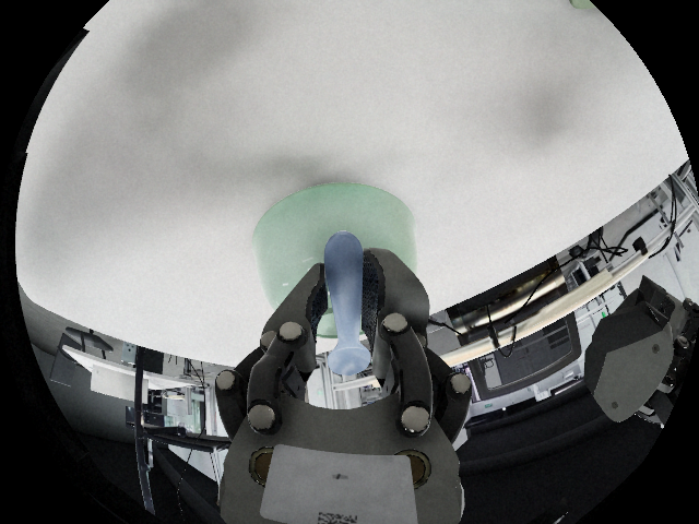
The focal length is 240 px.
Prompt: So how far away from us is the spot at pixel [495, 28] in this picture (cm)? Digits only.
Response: 7

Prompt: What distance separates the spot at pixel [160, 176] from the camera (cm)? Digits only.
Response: 12

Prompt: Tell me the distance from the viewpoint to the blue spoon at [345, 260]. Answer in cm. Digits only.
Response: 12

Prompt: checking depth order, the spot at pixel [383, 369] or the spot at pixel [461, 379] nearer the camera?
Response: spot at pixel [461, 379]

